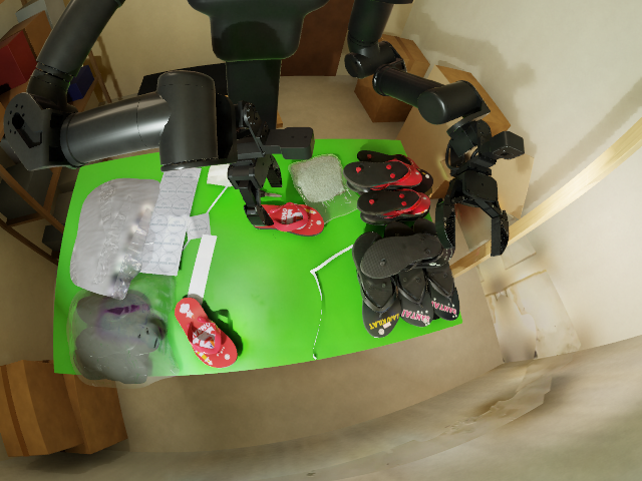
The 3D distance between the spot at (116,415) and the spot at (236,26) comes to 163 centimeters.
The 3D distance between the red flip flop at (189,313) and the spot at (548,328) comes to 164 centimeters.
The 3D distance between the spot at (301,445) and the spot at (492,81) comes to 215 centimeters.
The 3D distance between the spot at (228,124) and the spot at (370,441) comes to 117 centimeters.
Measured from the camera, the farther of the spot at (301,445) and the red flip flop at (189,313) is the spot at (301,445).
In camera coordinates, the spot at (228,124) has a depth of 36 centimeters.
